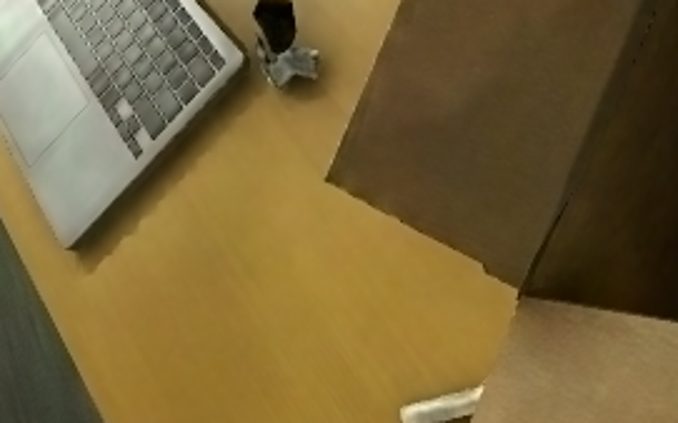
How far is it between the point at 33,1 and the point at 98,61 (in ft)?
0.413

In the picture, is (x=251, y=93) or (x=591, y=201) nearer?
(x=591, y=201)

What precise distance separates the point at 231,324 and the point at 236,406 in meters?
0.061

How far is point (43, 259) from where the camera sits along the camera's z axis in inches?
31.91

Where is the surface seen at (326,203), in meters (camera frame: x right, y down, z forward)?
(-0.007, -0.005, 0.663)

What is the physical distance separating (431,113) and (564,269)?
0.071 m

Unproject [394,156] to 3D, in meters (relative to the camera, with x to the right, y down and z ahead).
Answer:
(0.018, -0.017, 0.294)

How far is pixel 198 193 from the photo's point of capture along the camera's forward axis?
2.416ft

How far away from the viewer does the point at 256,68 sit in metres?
0.748

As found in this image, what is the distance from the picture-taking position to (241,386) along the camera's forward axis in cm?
64.9

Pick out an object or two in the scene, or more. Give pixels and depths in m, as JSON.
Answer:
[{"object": "open laptop", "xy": [143, 41], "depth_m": 0.811}]

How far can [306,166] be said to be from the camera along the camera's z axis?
685 mm

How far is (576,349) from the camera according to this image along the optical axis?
272mm

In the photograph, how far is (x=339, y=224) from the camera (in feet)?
2.133

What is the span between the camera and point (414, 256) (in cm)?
60.6

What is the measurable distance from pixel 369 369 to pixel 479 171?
0.321 meters

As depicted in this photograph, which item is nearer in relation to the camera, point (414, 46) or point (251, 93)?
point (414, 46)
